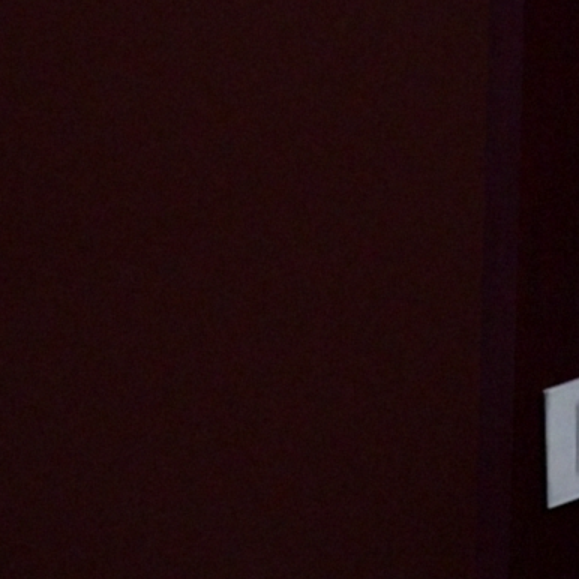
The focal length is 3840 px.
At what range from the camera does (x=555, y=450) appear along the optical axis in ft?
7.091

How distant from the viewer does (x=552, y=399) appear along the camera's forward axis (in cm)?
214.8

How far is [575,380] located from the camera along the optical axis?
215.8cm

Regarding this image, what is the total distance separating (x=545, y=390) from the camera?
2144 mm

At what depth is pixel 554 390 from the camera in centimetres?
214.7
